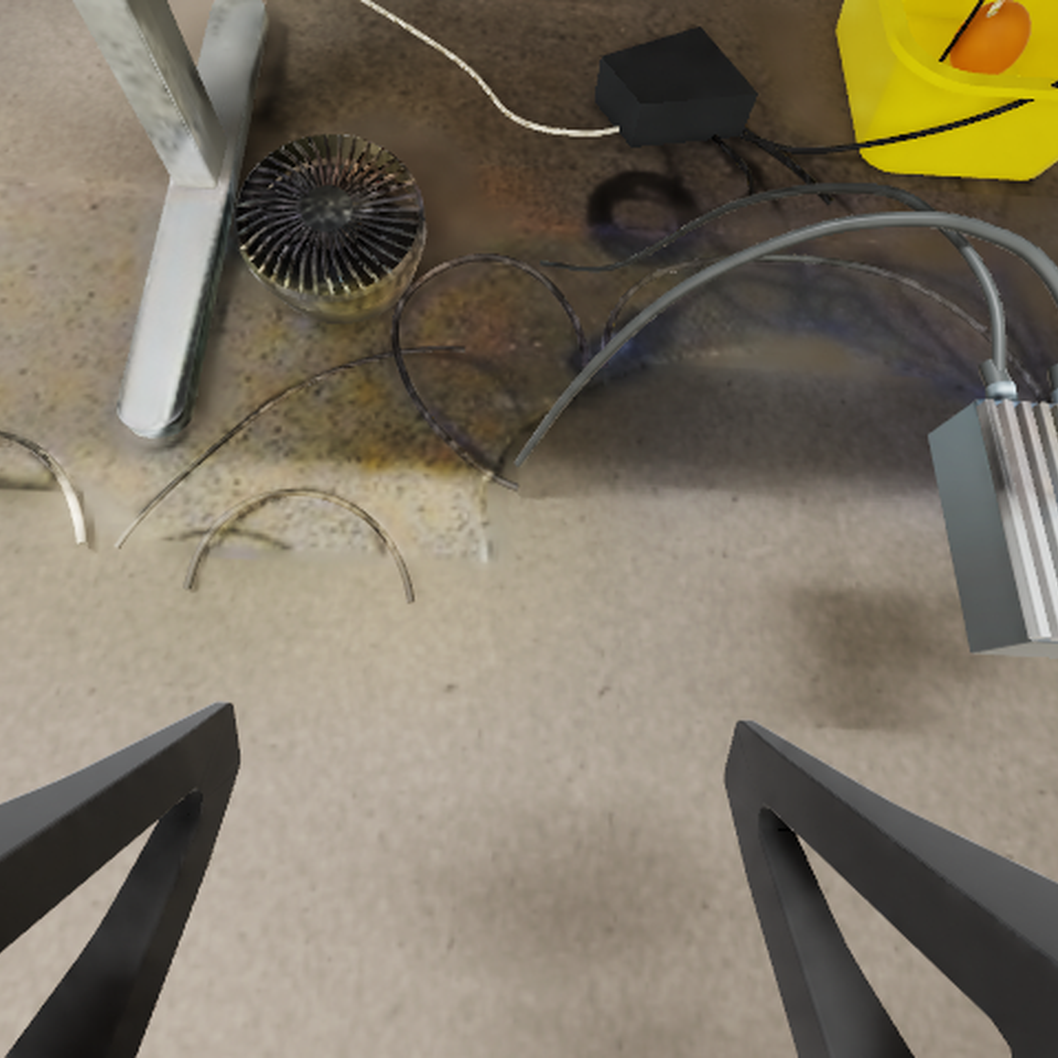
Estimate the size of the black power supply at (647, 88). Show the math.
True size ≈ 19.1 cm
Edge pixels: (595, 94), (745, 79)
Size in pixels = √((745 - 595)² + (94 - 79)²) = 151 px
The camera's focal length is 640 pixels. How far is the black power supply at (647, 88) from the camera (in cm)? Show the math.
Distance = focal length × true size / size in pixels = 640 × 19.1 / 151 = 81.0 cm
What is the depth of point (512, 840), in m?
0.573
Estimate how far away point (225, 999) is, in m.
0.526
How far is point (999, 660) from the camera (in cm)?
64.2
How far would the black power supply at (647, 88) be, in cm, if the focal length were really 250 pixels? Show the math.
Distance = focal length × true size / size in pixels = 250 × 19.1 / 151 = 31.6 cm
